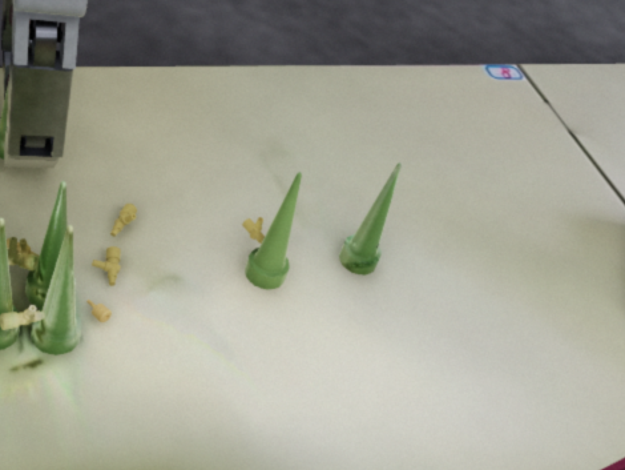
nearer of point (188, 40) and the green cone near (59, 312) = green cone near (59, 312)
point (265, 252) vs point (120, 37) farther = point (120, 37)
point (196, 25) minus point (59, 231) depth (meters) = 1.6
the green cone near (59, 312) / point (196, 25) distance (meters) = 1.7
